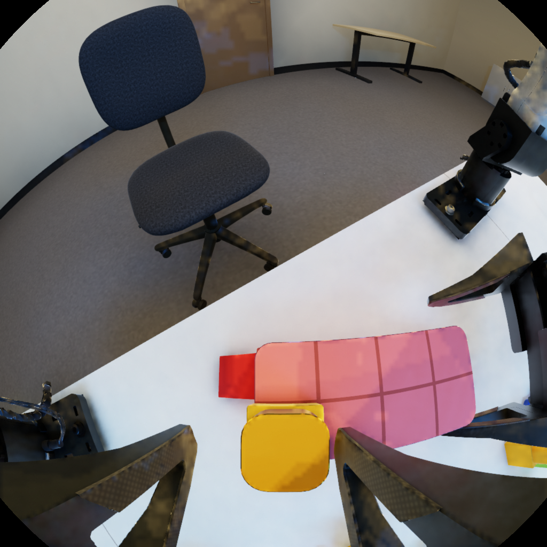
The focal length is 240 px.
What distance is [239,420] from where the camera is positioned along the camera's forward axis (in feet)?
0.535

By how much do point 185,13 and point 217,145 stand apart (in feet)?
1.785

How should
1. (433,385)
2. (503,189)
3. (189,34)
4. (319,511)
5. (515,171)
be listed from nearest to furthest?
1. (433,385)
2. (319,511)
3. (515,171)
4. (503,189)
5. (189,34)

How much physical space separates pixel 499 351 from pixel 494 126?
23.7cm

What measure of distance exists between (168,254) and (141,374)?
1045 millimetres

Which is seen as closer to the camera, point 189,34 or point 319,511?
point 319,511

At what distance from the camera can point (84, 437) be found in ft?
0.438

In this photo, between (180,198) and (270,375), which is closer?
(270,375)

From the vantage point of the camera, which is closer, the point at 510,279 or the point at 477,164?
the point at 510,279

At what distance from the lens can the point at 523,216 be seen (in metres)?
0.250

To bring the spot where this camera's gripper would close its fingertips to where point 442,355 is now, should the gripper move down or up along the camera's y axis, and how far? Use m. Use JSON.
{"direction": "up", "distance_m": 0.018}

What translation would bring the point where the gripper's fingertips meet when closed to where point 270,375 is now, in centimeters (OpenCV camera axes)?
(0.2, -1.4, 3.4)

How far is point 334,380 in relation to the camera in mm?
106

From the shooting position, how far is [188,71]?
61.6 cm

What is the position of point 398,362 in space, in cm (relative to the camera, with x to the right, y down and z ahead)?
(6.3, 4.5, 10.7)

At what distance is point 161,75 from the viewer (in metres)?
0.574

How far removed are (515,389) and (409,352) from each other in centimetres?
20.5

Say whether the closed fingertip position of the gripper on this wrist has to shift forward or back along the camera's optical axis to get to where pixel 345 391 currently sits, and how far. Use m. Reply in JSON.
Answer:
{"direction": "forward", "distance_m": 0.028}

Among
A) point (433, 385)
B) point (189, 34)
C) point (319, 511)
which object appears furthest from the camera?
point (189, 34)

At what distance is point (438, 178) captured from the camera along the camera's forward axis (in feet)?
0.922

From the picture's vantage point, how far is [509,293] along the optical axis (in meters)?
0.124

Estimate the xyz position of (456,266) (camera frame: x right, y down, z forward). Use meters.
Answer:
(0.201, -0.008, 0.215)

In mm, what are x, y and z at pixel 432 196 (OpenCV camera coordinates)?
(190, -92, 238)

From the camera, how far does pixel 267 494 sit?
13.2 centimetres

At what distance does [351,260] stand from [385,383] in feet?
0.456

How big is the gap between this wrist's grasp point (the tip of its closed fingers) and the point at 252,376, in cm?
7.4

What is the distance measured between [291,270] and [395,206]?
0.152 meters
